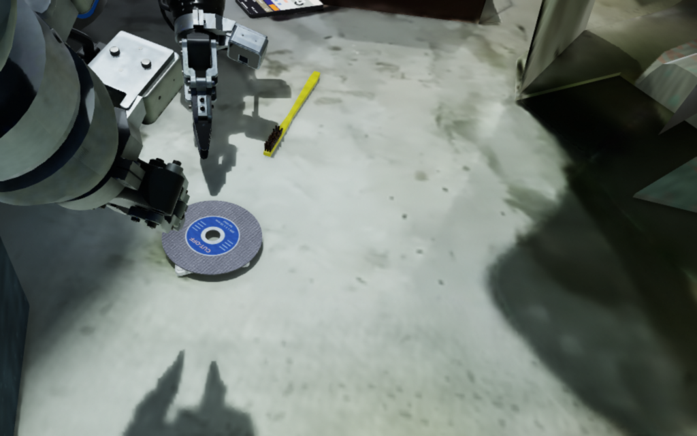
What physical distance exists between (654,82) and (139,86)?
35.71 inches

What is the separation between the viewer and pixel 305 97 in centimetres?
83.3

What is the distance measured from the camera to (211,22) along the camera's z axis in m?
0.669

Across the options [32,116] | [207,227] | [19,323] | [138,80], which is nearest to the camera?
[32,116]

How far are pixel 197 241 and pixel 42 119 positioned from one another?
40.7 cm

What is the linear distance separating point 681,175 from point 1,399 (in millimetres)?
852

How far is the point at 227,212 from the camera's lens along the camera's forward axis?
657mm

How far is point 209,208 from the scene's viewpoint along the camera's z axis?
0.657 metres

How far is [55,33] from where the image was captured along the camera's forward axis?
233 millimetres

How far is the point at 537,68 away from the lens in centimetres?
92.7

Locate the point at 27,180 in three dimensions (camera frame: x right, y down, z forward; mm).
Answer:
(-136, -16, 249)

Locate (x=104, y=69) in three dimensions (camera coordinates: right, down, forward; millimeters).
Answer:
(-136, -83, 328)

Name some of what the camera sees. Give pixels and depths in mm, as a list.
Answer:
- yellow brush (301, 98): 829 mm
- grey grinding disc (207, 256): 610 mm

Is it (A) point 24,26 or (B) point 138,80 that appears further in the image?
(B) point 138,80

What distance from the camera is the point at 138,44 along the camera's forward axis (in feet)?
1.121

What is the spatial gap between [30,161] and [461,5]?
37.33 inches

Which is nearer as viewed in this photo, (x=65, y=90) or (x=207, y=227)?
(x=65, y=90)

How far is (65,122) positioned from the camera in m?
0.237
